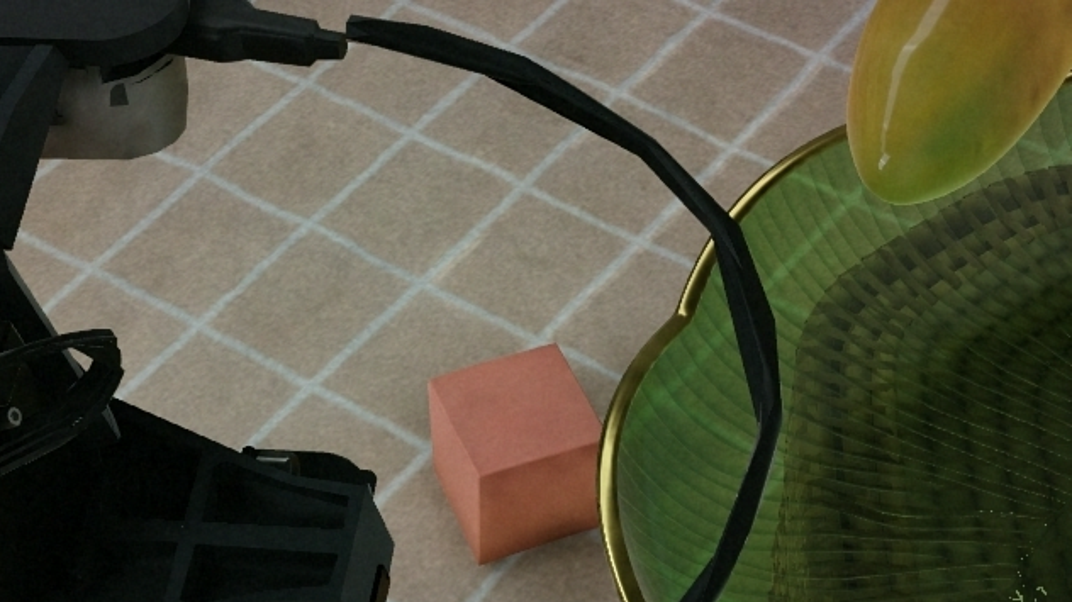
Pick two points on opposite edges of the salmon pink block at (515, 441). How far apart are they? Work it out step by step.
Physical size ≈ 4.7 cm
Endpoints: (490, 361), (548, 542)
Apparent size = √((548 − 490)² + (542 − 361)²) = 190 px
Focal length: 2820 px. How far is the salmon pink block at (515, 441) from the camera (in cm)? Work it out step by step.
Distance from the camera = focal length × physical size / apparent size = 2820 × 4.7 / 190 = 69.8 cm
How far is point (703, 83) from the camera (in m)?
0.820
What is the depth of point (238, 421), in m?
0.734
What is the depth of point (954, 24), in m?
0.439
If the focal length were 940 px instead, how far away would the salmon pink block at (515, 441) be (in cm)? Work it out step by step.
Distance from the camera = focal length × physical size / apparent size = 940 × 4.7 / 190 = 23.3 cm
